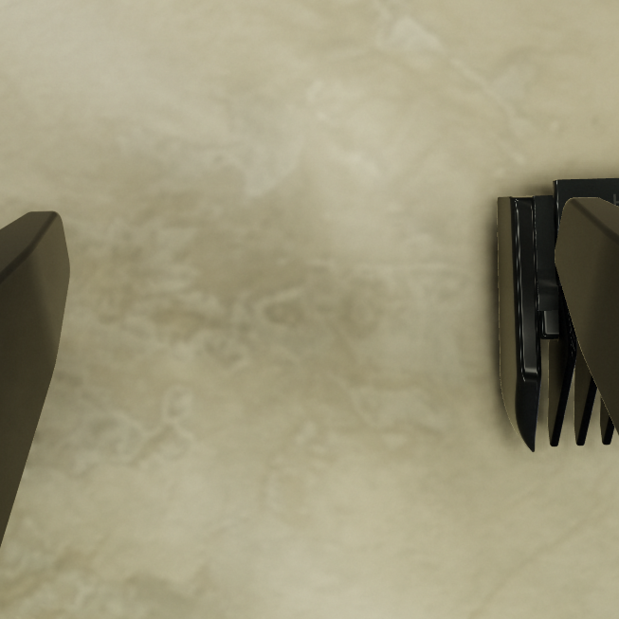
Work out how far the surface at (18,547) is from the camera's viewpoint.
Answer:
162 mm
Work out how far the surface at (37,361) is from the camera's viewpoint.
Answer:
99 mm
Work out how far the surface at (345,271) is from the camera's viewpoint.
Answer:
160 mm
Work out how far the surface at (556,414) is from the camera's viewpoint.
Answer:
157 mm
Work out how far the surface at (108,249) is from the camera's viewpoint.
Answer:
156 mm
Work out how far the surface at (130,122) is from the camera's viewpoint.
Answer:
154 mm
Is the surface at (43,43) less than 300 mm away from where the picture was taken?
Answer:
yep
